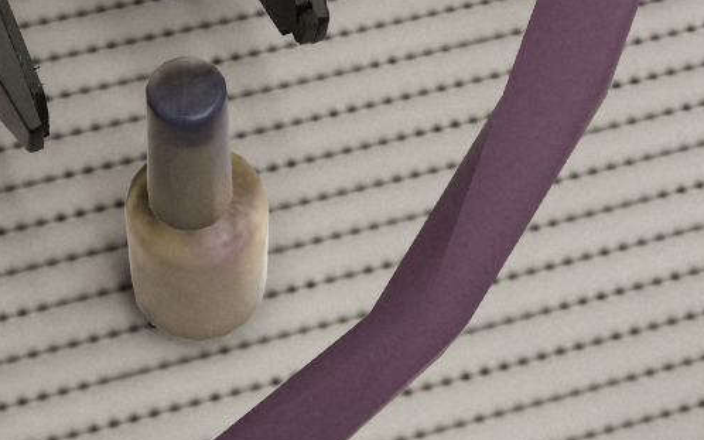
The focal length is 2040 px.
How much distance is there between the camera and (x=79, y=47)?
17.28 inches

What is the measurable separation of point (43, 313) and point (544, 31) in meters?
0.279

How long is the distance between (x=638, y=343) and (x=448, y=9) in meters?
0.088

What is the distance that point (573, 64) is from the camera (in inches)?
5.63

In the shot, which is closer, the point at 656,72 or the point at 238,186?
the point at 238,186

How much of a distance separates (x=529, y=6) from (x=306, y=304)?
0.288 feet

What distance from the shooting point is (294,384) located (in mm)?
163

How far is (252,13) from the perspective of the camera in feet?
1.462

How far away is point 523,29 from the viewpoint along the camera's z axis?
1.468 feet

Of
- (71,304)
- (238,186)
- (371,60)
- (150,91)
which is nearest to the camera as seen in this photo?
(150,91)

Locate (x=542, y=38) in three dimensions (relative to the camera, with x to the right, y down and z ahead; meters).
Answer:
(0.013, -0.013, 0.143)

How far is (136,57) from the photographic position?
1.437 feet

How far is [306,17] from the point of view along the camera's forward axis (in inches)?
14.77

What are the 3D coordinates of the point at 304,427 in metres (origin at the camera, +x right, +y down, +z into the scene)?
(-0.004, 0.016, 0.163)

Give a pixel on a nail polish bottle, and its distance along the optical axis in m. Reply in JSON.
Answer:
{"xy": [229, 266], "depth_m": 0.380}

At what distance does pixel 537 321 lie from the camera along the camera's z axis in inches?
16.33

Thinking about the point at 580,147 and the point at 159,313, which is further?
the point at 580,147

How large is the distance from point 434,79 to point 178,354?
0.274ft
